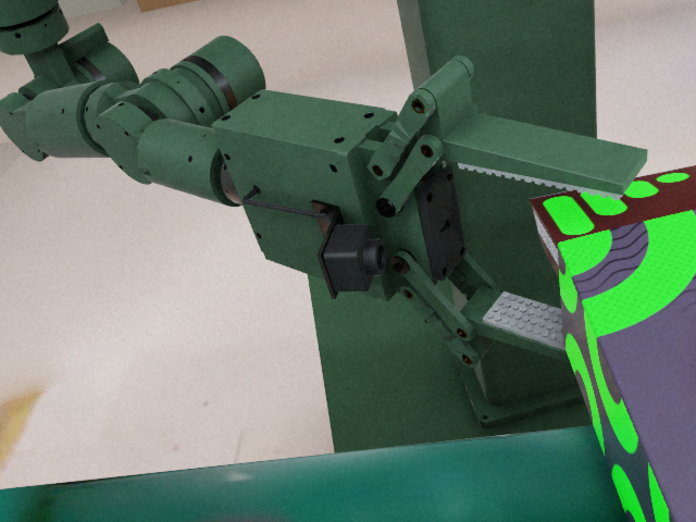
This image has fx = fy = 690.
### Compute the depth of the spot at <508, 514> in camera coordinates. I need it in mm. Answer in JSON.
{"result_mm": 238}

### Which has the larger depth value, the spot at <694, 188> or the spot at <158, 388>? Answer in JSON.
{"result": "spot at <158, 388>"}

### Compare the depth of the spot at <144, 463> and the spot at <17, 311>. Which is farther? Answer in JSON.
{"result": "spot at <17, 311>"}

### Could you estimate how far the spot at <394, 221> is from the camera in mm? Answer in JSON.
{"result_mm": 326}

